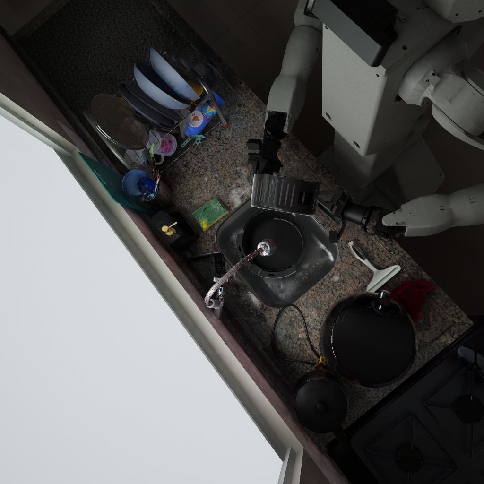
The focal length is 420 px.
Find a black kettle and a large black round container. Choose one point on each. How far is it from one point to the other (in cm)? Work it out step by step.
Black kettle: pixel (323, 412), depth ≈ 117.1 cm
Large black round container: pixel (368, 336), depth ≈ 107.7 cm
Gap in the image plane ≈ 25.0 cm
Depth gap = 117.1 - 107.7 = 9.4 cm
Straight-line distance = √(gap in the image plane² + depth gap²) = √(25.0² + 9.4²) = 26.7 cm
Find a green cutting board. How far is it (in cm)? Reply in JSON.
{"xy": [121, 198], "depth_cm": 134.5}
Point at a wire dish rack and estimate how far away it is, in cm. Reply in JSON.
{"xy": [203, 84], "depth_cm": 134.9}
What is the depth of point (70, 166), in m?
1.293
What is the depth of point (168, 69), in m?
1.267
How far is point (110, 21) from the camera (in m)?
1.752
